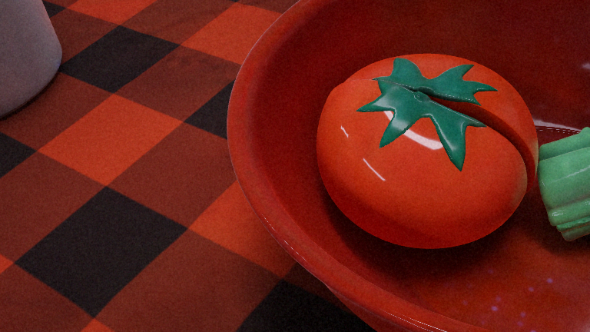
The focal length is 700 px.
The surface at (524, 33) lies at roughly 23.7 cm from the camera.
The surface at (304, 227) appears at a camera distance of 18.1 cm.
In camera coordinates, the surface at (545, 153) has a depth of 19.4 cm.
